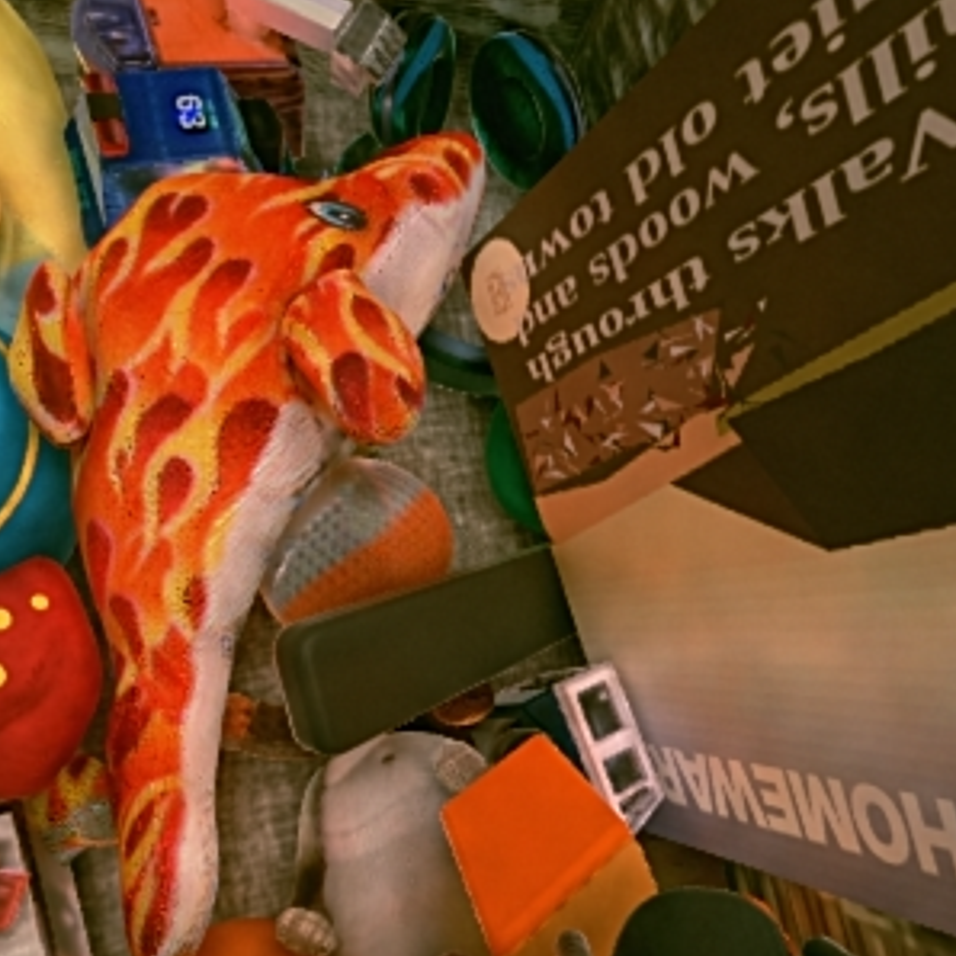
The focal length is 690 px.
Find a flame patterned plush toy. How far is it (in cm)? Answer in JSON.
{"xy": [165, 412], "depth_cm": 21.1}
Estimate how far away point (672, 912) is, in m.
0.126
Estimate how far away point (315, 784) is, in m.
0.274
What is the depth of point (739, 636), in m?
0.232
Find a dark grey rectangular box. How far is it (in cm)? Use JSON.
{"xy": [389, 668], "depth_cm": 23.2}
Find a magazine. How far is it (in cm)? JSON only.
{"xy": [935, 697], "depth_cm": 18.5}
